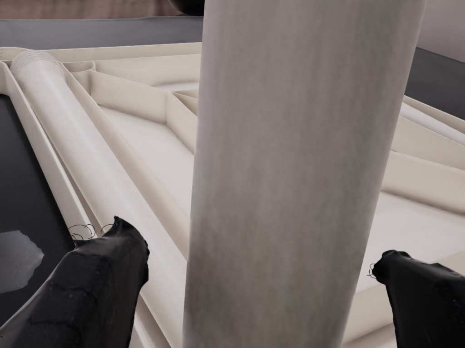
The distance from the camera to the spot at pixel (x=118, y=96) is 0.508 meters.
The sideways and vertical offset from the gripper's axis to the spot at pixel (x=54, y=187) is 0.145 meters to the left and 0.095 meters down.
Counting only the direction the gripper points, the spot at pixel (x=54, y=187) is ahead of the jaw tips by 0.207 meters.
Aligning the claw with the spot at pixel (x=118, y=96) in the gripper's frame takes 0.142 meters to the left and 0.081 meters down.
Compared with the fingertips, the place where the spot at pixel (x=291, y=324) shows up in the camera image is lower.
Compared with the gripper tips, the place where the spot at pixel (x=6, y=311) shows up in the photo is lower.
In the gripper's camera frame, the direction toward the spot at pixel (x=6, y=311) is down.
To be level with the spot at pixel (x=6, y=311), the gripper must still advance 0.099 meters.
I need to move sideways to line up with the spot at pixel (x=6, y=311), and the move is 0.134 meters to the left.
